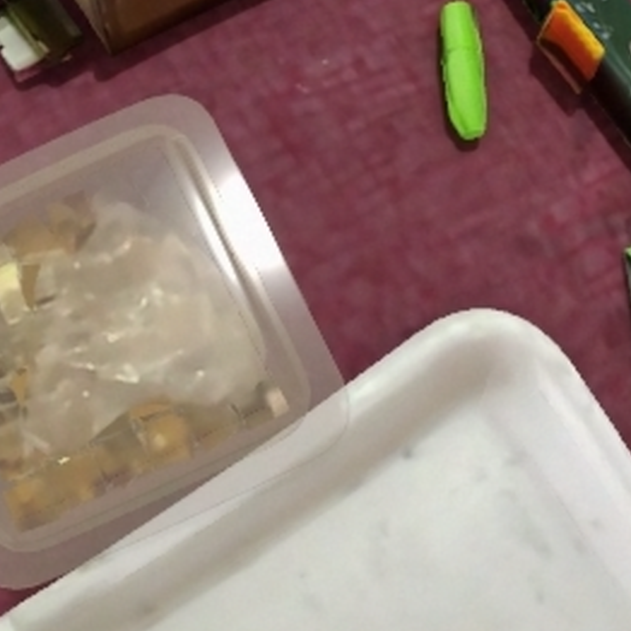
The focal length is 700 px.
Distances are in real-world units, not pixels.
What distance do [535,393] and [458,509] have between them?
0.041 metres

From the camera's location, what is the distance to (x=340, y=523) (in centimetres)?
19.7

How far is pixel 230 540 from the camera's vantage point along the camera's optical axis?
0.181m

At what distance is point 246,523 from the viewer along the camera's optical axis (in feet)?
0.594

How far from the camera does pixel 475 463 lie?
20.5cm

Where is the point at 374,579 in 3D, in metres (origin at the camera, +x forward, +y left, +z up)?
(0.195, -0.018, -0.077)

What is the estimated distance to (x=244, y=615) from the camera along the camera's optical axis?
188mm

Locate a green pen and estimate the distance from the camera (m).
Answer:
(463, 32), 0.220 m

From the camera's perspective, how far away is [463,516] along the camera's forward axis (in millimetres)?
201

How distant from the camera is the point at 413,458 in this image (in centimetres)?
20.2

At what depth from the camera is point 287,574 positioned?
19.2cm

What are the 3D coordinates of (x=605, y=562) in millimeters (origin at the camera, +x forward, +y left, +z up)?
(199, -92, -77)
